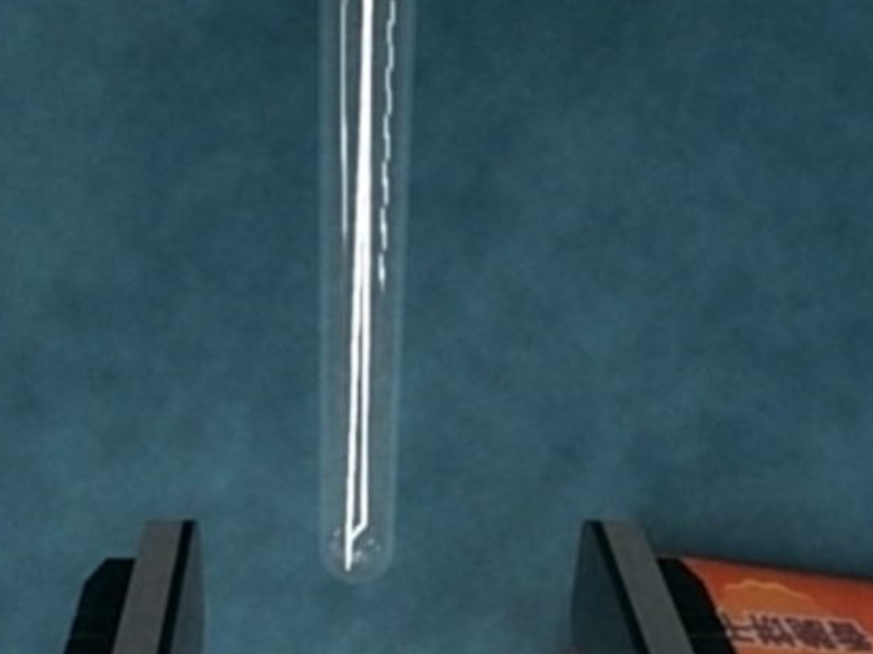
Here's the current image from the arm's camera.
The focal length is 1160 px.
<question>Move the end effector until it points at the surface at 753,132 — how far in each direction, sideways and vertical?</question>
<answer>right 3.4 inches, up 0.9 inches</answer>
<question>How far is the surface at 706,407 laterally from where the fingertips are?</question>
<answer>right 3.5 inches</answer>
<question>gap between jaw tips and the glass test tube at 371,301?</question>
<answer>~4.3 inches</answer>
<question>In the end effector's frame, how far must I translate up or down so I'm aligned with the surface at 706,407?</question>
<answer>down 2.0 inches</answer>
